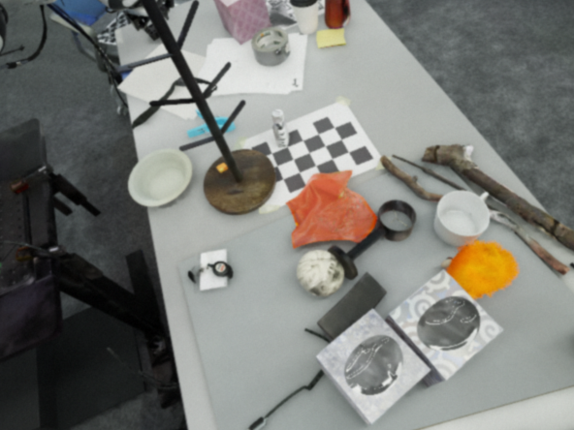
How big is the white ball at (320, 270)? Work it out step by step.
Physical span ≈ 8.2 cm
Endpoints: (320, 249), (320, 296)
Span in the image = 296 - 249 = 47 px
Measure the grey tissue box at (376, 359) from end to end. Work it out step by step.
Physical span ≈ 12.1 cm
Endpoints: (341, 393), (400, 338)
Span in the image = √((400 - 341)² + (393 - 338)²) = 81 px
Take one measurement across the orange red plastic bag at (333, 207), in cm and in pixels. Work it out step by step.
Physical span ≈ 16.0 cm
Endpoints: (292, 212), (367, 204)
Span in the image = √((367 - 292)² + (212 - 204)²) = 75 px
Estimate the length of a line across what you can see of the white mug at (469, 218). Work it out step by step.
Physical span ≈ 9.1 cm
Endpoints: (435, 218), (489, 218)
Span in the image = 489 - 435 = 54 px
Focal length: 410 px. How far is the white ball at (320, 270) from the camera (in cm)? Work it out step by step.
Distance from the camera = focal length · physical span / span in the image = 410 · 8.2 / 47 = 71.5 cm
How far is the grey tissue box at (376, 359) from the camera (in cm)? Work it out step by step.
Distance from the camera = focal length · physical span / span in the image = 410 · 12.1 / 81 = 61.2 cm
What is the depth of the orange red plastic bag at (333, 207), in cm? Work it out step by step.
Distance from the camera = focal length · physical span / span in the image = 410 · 16.0 / 75 = 87.5 cm
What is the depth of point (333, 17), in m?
1.132
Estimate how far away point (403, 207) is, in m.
0.809
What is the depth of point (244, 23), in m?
1.161
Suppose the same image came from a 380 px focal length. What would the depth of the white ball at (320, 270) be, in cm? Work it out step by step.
Distance from the camera = focal length · physical span / span in the image = 380 · 8.2 / 47 = 66.3 cm
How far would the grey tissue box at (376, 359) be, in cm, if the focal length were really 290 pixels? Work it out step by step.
Distance from the camera = focal length · physical span / span in the image = 290 · 12.1 / 81 = 43.3 cm
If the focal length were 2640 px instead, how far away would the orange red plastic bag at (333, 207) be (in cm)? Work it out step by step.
Distance from the camera = focal length · physical span / span in the image = 2640 · 16.0 / 75 = 563.2 cm
